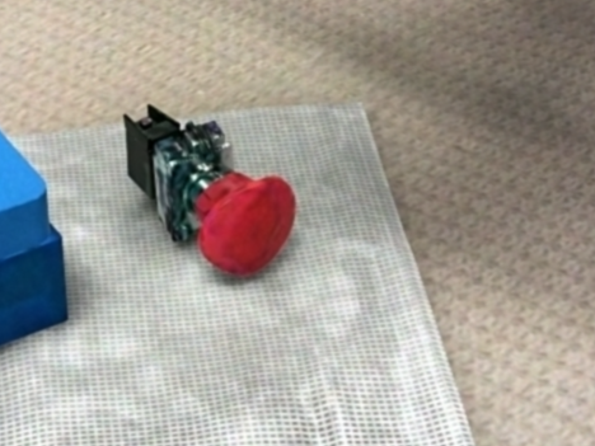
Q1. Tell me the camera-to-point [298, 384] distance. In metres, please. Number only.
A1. 0.684

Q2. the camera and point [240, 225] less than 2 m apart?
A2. yes

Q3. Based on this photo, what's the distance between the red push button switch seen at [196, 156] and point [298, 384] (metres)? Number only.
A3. 0.099

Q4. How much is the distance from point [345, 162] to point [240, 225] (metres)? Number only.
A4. 0.090

